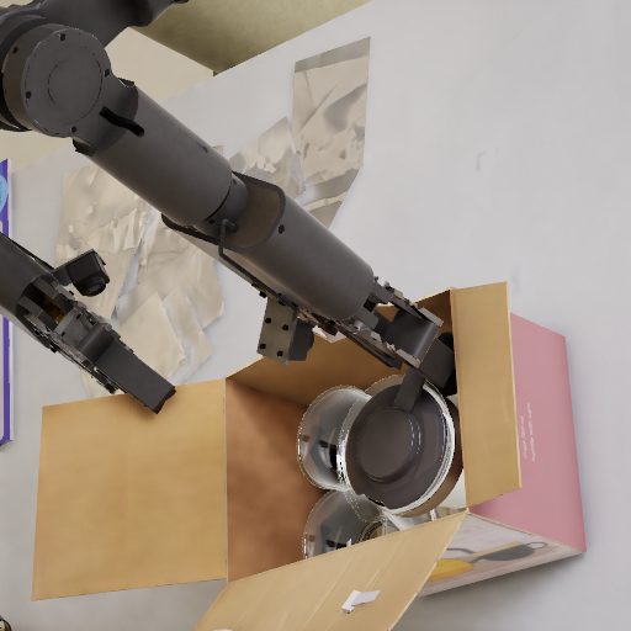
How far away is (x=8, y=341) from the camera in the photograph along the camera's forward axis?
1740mm

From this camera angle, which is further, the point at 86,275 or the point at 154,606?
the point at 154,606

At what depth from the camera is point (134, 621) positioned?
5.045ft

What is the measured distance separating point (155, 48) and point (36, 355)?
1.274m

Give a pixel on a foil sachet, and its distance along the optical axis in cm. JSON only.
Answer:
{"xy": [196, 346], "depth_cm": 157.2}

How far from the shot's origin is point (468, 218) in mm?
1419

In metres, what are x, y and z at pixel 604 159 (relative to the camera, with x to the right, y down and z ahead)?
(0.202, -0.109, 1.350)

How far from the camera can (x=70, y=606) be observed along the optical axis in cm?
159.3

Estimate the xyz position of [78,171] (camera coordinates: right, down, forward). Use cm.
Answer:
(-21.4, -13.0, 174.4)

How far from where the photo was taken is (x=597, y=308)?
4.327 feet

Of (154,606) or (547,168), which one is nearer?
(547,168)

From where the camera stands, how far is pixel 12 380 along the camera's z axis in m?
1.726

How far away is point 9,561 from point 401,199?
1.590 feet

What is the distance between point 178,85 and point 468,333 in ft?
5.576

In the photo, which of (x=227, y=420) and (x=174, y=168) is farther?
(x=227, y=420)

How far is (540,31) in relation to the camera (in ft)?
4.665

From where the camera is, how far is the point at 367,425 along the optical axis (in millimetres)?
1253

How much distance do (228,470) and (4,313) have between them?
222 mm
